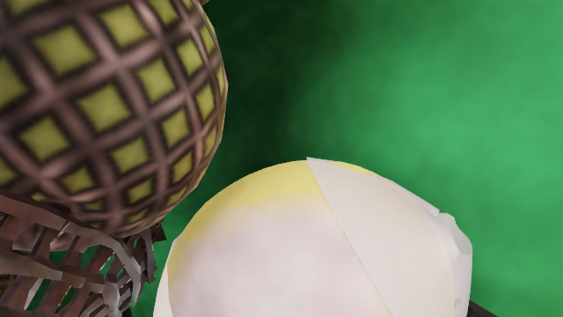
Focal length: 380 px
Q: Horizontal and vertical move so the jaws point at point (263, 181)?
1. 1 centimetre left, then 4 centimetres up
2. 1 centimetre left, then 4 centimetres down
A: 1
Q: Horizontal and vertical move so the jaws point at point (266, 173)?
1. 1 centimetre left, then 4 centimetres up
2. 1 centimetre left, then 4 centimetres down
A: 1
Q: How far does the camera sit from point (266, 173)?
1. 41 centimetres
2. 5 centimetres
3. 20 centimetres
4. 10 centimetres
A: 4
